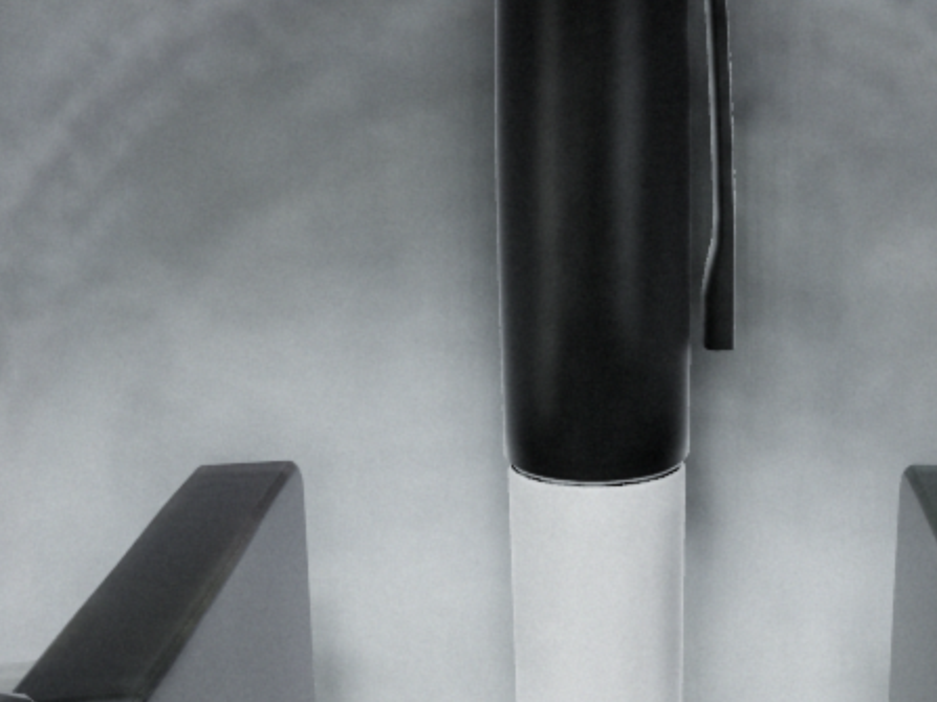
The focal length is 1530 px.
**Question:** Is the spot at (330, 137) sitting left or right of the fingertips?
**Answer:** Left

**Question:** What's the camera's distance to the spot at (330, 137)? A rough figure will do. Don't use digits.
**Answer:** Twelve centimetres

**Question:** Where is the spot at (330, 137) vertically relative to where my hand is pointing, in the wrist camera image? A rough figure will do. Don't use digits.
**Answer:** Three centimetres up

